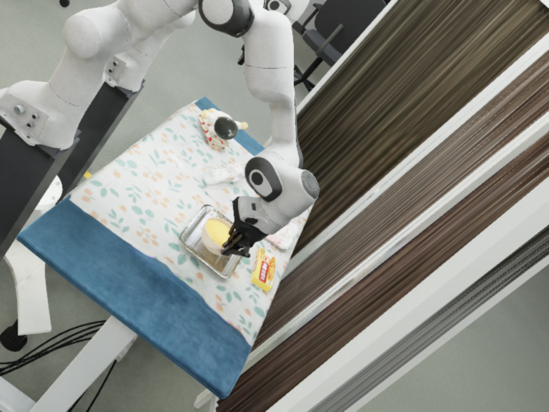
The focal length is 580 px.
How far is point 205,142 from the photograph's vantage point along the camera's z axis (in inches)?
80.52

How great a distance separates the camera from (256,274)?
65.74 inches

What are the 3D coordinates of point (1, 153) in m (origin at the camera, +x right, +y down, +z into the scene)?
(-0.707, -0.136, 1.511)

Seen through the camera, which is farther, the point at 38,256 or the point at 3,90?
the point at 3,90

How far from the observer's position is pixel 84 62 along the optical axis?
1335 millimetres

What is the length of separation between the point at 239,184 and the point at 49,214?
773mm

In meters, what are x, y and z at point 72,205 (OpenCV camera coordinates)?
(-0.490, -0.001, 1.417)

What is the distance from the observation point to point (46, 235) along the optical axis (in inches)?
51.24

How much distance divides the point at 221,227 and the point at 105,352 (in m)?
0.45

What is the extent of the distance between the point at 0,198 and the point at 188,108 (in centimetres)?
78.1

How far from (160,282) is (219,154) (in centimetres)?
72.8

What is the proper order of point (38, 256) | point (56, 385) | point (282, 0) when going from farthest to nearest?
point (282, 0), point (56, 385), point (38, 256)

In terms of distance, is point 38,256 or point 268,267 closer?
point 38,256

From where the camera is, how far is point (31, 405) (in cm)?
175.3

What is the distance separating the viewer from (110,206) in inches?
59.11

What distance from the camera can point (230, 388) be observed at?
1.34 m

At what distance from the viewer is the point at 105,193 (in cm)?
152.2

